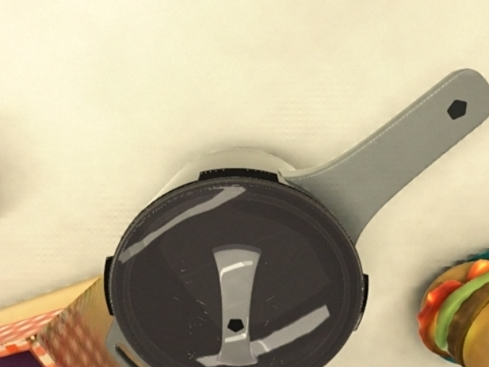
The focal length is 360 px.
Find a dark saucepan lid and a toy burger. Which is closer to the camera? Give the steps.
Dark saucepan lid: pixel (261, 288), depth ≈ 14.5 cm
Toy burger: pixel (485, 302), depth ≈ 20.3 cm
Comparison: 14.5 < 20.3
Answer: dark saucepan lid
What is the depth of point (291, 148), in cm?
21.6
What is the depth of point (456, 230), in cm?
23.7
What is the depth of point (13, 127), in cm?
21.1
